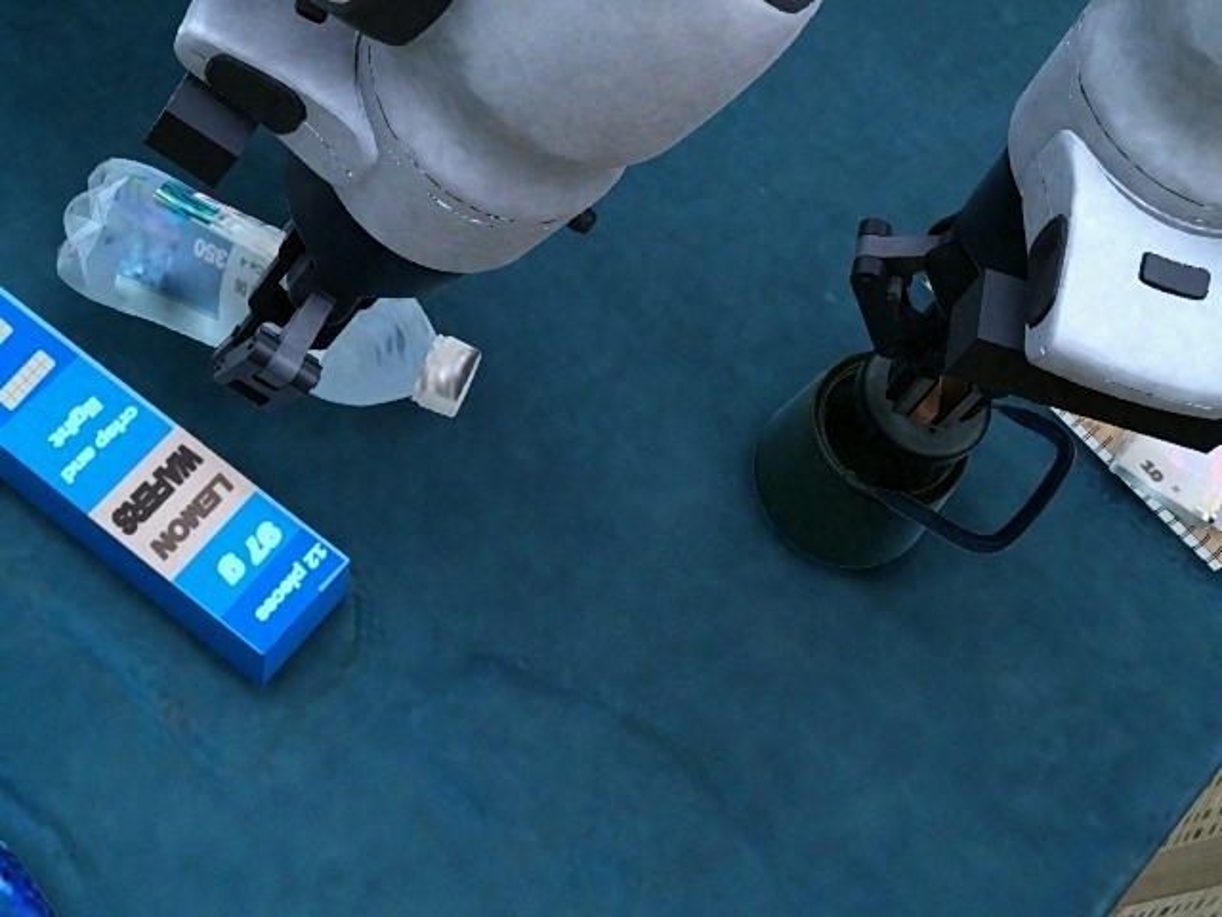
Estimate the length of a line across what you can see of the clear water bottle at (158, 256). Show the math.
Actual size ≈ 5.7 cm
Opposite edges: (131, 315), (192, 188)
Apparent size = √((192 − 131)² + (315 − 188)²) = 141 px
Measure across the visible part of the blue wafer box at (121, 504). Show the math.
Actual size ≈ 6.6 cm
Opposite edges: (87, 547), (183, 428)
Apparent size = √((183 − 87)² + (547 − 428)²) = 153 px
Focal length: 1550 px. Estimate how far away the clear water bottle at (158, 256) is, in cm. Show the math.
Distance from the camera = focal length × actual size ÷ apparent size = 1550 × 5.7 ÷ 141 = 62.7 cm
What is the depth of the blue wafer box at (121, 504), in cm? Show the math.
Distance from the camera = focal length × actual size ÷ apparent size = 1550 × 6.6 ÷ 153 = 66.9 cm
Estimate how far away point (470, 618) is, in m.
0.680
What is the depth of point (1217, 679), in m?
0.749
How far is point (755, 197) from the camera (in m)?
0.801
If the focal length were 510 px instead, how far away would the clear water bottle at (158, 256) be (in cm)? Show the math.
Distance from the camera = focal length × actual size ÷ apparent size = 510 × 5.7 ÷ 141 = 20.6 cm
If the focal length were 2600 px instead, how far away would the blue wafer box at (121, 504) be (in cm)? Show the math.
Distance from the camera = focal length × actual size ÷ apparent size = 2600 × 6.6 ÷ 153 = 112.2 cm
